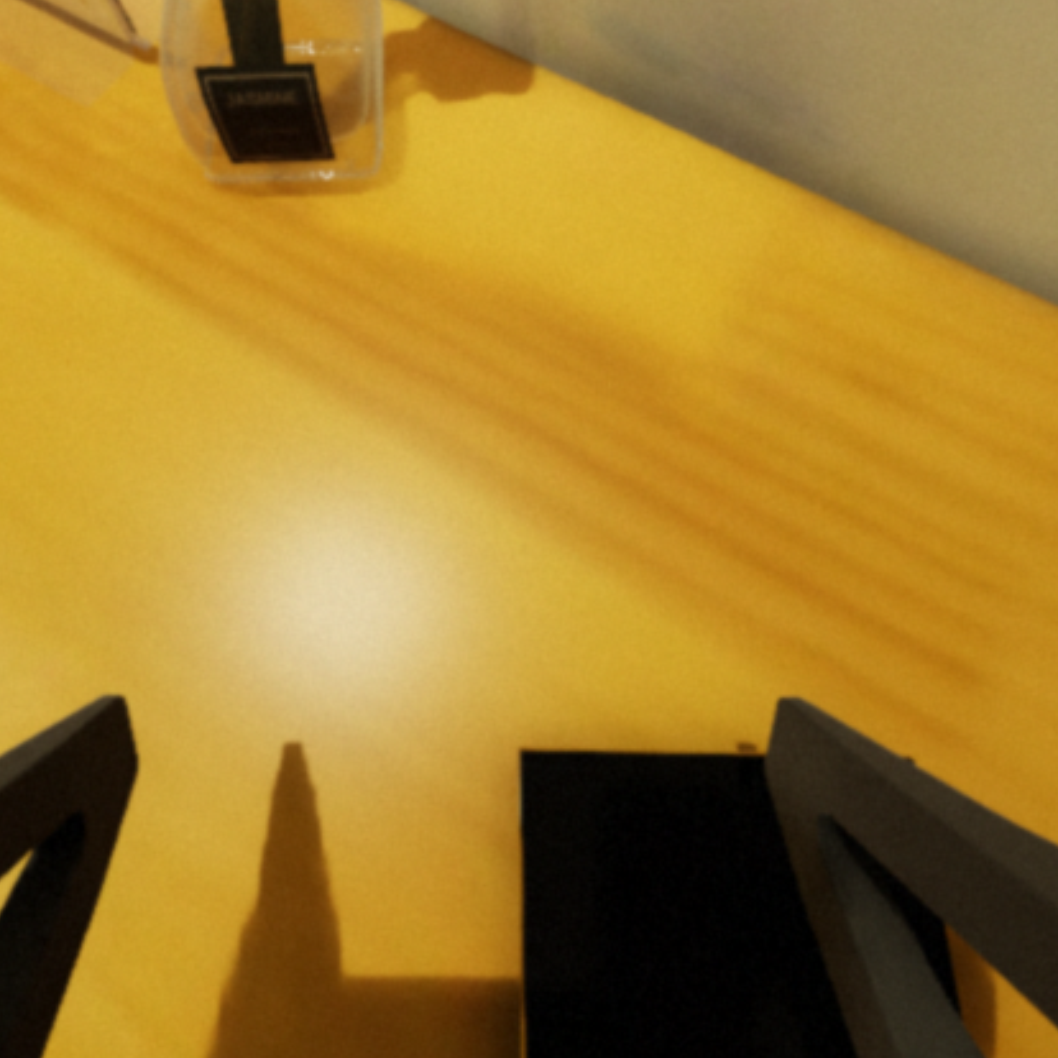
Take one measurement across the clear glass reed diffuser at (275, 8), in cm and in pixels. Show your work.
True size ≈ 5.4 cm
Edge pixels: (164, 8), (380, 8)
Size in pixels = 380 − 164 = 216 px
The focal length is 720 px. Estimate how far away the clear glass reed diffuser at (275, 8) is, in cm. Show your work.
Distance from the camera = focal length × true size / size in pixels = 720 × 5.4 / 216 = 18.0 cm
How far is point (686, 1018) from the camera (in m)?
0.132
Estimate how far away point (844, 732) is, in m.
0.089
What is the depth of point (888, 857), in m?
0.077
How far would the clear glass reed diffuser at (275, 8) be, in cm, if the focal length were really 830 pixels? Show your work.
Distance from the camera = focal length × true size / size in pixels = 830 × 5.4 / 216 = 20.8 cm
